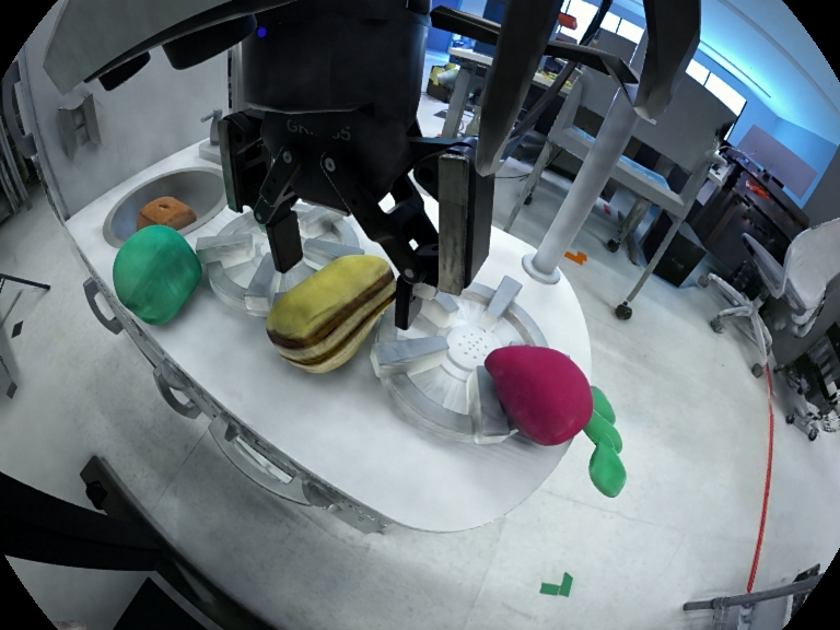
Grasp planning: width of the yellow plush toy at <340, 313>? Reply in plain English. Something like 52 millimetres.
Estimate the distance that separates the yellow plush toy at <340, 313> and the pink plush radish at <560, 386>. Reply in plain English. My estimate is 124 millimetres.
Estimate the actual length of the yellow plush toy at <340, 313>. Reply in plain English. Estimated 87 millimetres.
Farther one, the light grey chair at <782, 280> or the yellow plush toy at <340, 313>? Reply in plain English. Probably the light grey chair.
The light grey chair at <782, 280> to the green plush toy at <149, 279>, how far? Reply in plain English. About 1869 millimetres, straight-line.
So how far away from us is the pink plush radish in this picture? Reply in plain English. About 158 millimetres.
